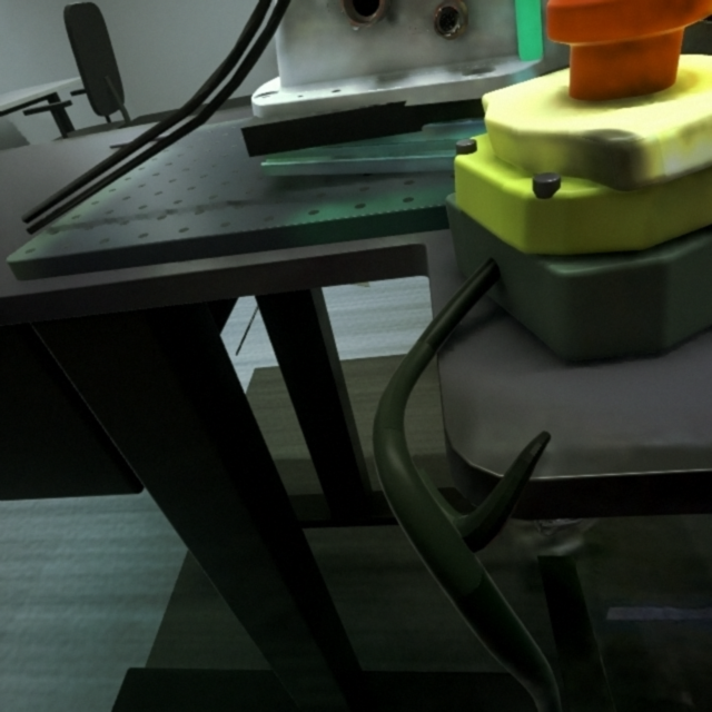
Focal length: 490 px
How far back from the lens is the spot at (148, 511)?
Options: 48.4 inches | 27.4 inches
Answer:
48.4 inches
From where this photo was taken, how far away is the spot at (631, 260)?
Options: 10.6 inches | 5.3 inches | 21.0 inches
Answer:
5.3 inches
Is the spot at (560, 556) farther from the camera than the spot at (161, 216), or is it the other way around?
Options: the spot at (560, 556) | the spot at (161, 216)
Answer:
the spot at (560, 556)
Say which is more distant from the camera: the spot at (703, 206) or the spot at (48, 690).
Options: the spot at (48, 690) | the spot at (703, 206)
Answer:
the spot at (48, 690)
